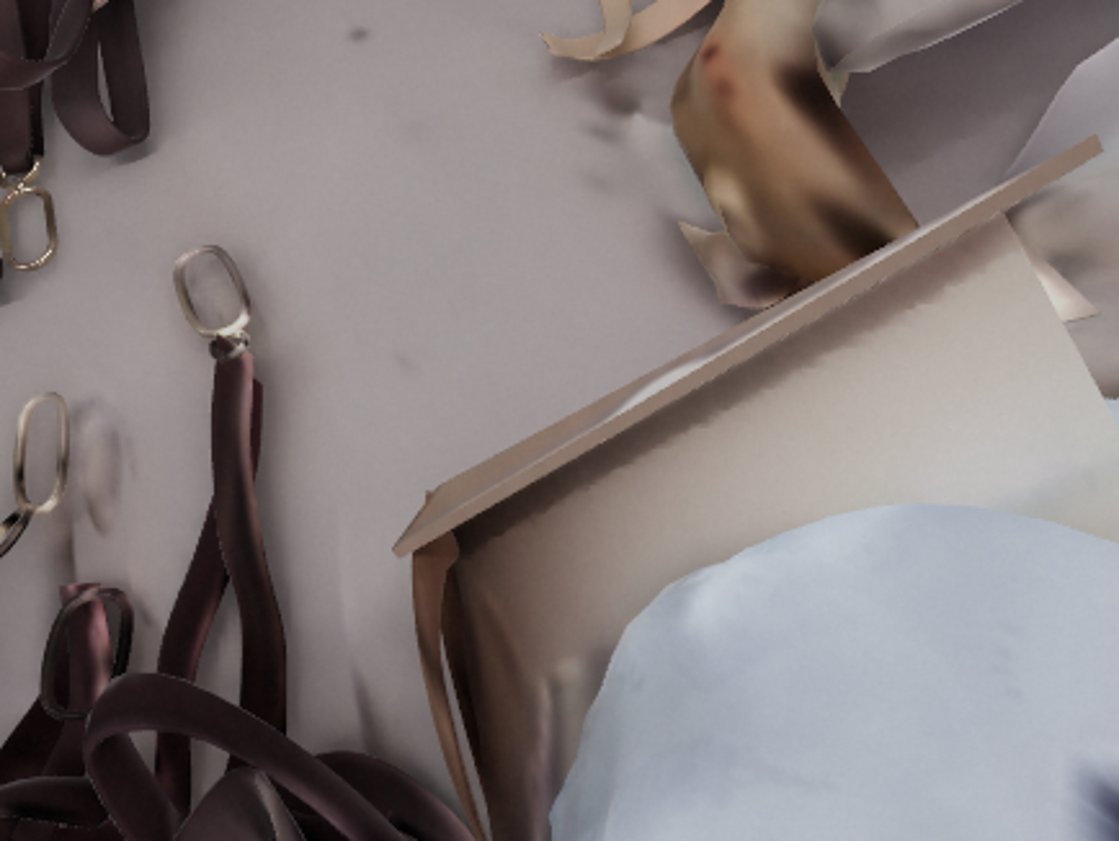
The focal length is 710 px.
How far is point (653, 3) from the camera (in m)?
0.305
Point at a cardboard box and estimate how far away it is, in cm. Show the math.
Location: (746, 437)
Edge pixels: (467, 680), (1090, 374)
Span in pixels = sqrt((1090 - 467)^2 + (680 - 374)^2) = 694 px
Physical span: about 15.4 cm
Distance from the camera = focal length * physical span / span in pixels = 710 * 15.4 / 694 = 15.8 cm
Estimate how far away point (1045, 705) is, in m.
0.112
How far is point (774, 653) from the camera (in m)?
0.139
